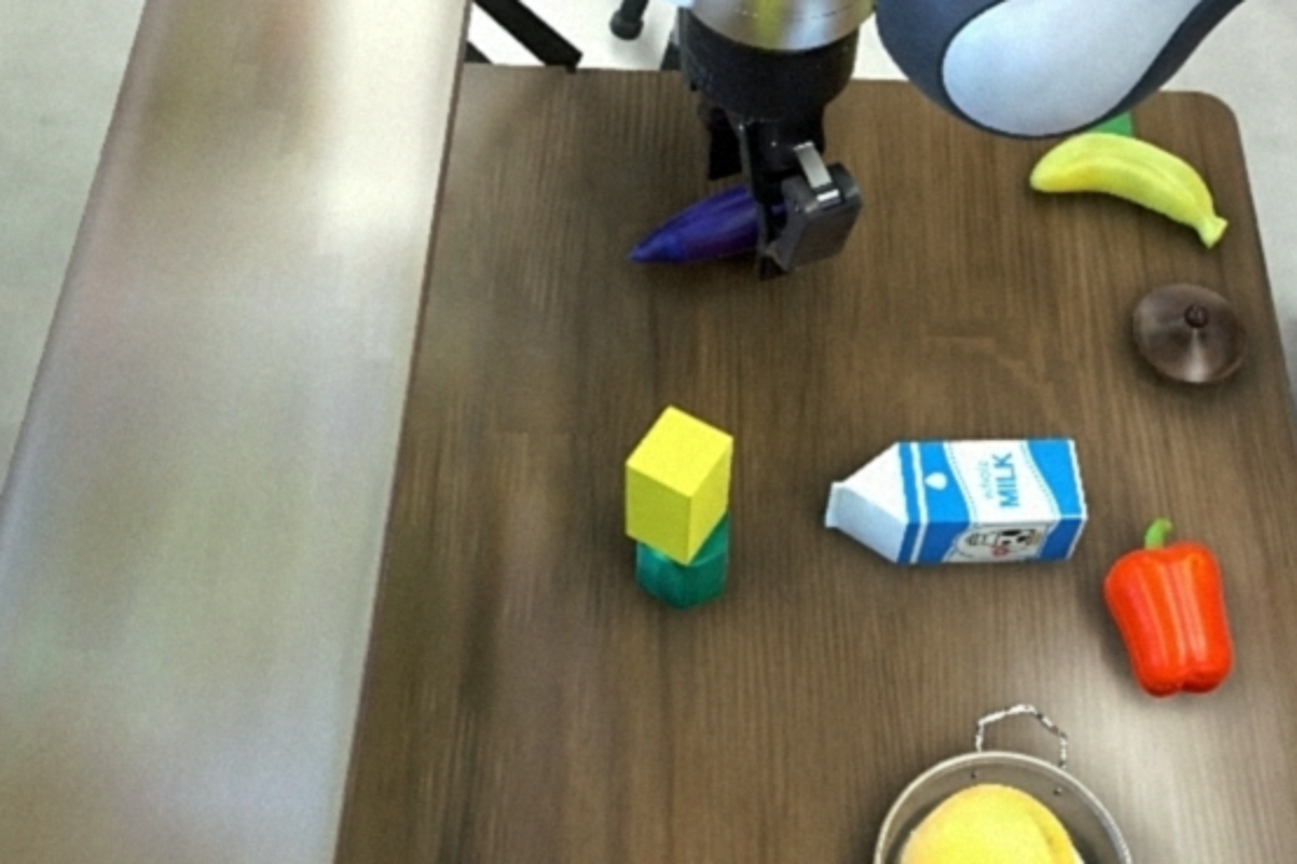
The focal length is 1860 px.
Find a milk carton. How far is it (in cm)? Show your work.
Position in the image: (916, 488)
Edge pixels: (828, 505), (1083, 498)
Size in pixels = sqrt((1083 - 828)^2 + (505 - 498)^2) = 255 px
Actual size ≈ 10.9 cm
Depth = focal length * actual size / size in pixels = 1860 * 10.9 / 255 = 79.5 cm
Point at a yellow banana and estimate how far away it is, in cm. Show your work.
Position in the image: (1115, 162)
Edge pixels: (1050, 152), (1212, 206)
Size in pixels = sqrt((1212 - 1050)^2 + (206 - 152)^2) = 171 px
Actual size ≈ 8.3 cm
Depth = focal length * actual size / size in pixels = 1860 * 8.3 / 171 = 90.3 cm
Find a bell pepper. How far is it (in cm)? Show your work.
Position in the image: (1195, 645)
Edge pixels: (1152, 524), (1179, 692)
Size in pixels = sqrt((1179 - 1152)^2 + (692 - 524)^2) = 170 px
Actual size ≈ 7.0 cm
Depth = focal length * actual size / size in pixels = 1860 * 7.0 / 170 = 76.6 cm
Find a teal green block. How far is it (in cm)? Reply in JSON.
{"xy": [689, 586], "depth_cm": 77.6}
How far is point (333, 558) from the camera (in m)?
0.656
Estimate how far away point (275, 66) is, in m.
0.787
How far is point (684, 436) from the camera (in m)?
0.728
